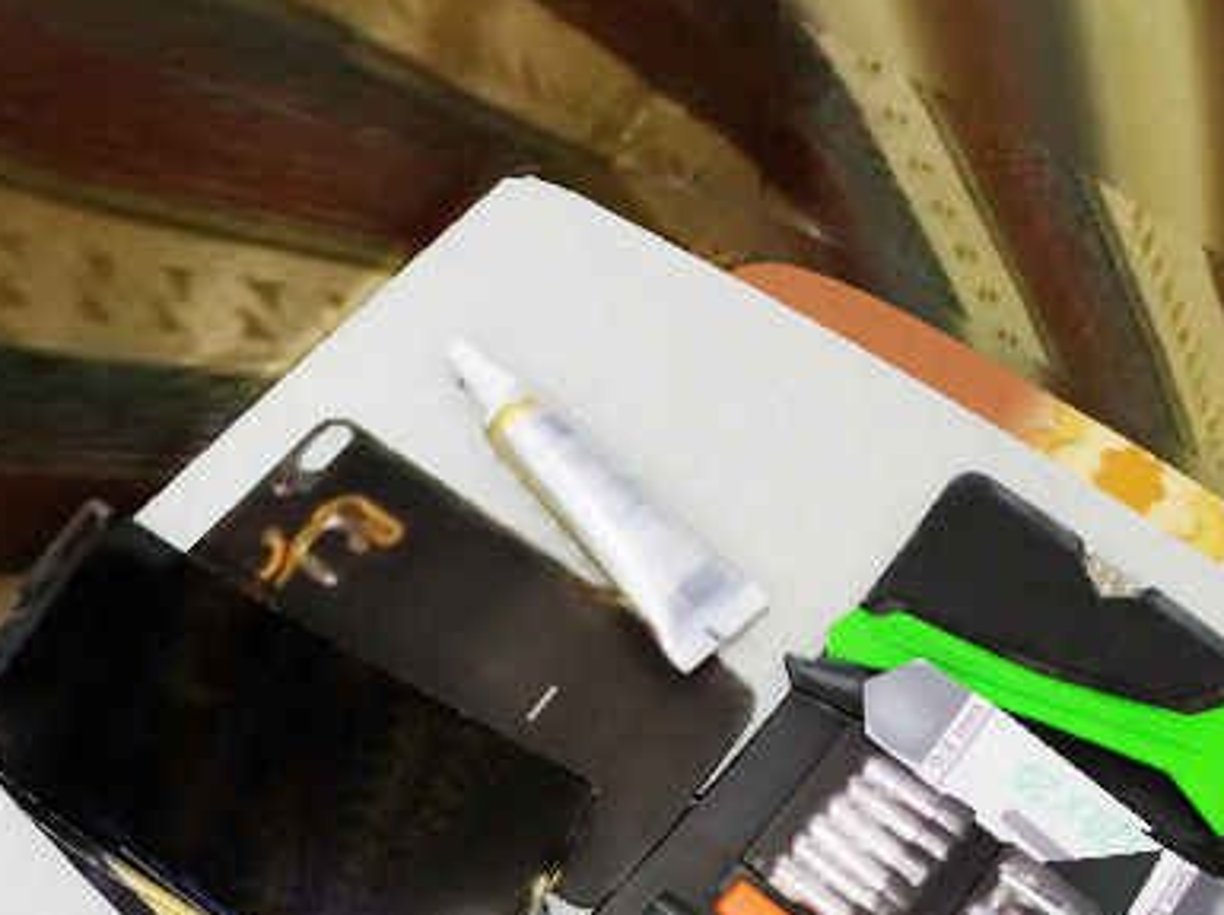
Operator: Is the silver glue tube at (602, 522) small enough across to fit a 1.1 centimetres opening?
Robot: no
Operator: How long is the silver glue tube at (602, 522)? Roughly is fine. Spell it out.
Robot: eight centimetres
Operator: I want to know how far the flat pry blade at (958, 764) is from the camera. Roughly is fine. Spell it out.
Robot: twenty-one centimetres
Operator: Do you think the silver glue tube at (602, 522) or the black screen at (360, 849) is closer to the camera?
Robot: the black screen
